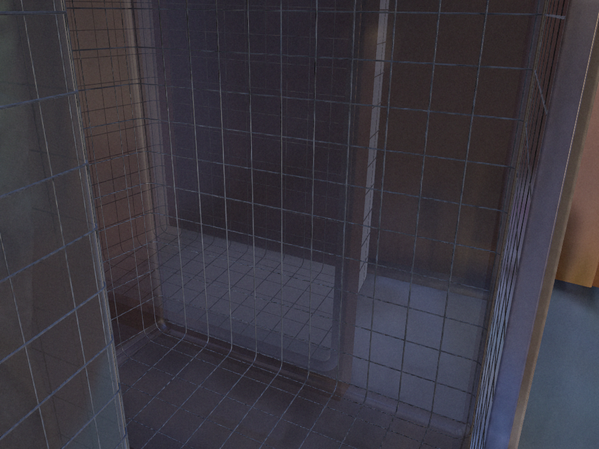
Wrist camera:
(1) What's the z-distance of the spot at 313,123 from the camera?
Solution: 44.8 centimetres.
(2) What's the z-distance of the spot at 3,107 from the camera?
Solution: 20.8 centimetres.
(3) What's the z-distance of the spot at 281,69 from the camera?
Solution: 44.6 centimetres.
(4) What's the z-distance of the spot at 550,335 from the camera?
Solution: 73.8 centimetres.
(5) What's the z-distance of the spot at 568,14 from the camera?
Solution: 18.7 centimetres.
(6) What's the z-distance of the spot at 594,190 from the camera?
Solution: 81.7 centimetres.
